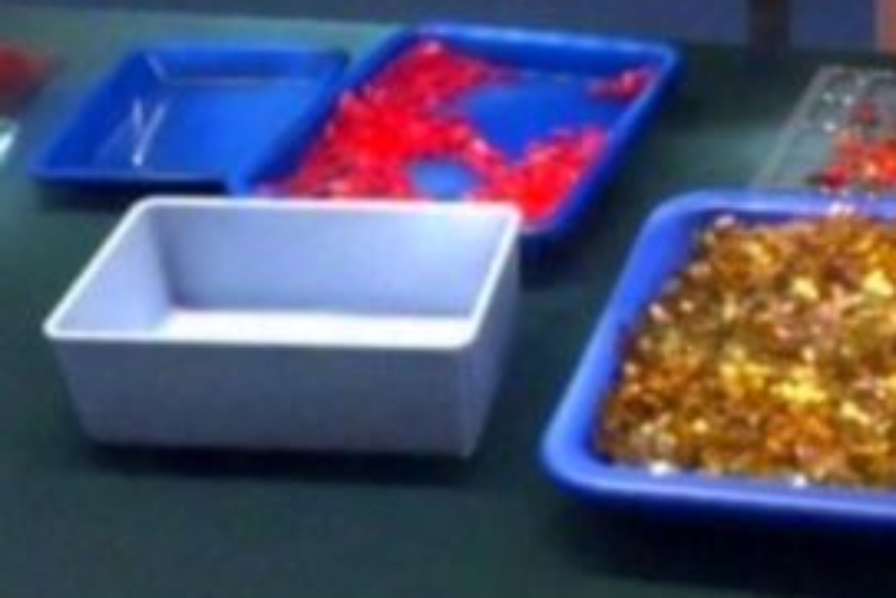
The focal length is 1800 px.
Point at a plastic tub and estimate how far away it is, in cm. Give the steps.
Location: (236, 348)
Edges: (53, 317), (515, 331)
Apparent span = sqrt((515 - 53)**2 + (331 - 317)**2) = 462 px
Real span ~ 20.3 cm
Distance from the camera = focal length * real span / apparent span = 1800 * 20.3 / 462 = 79.1 cm
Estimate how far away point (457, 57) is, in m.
1.101
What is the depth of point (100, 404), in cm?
79.3
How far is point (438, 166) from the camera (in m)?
1.000
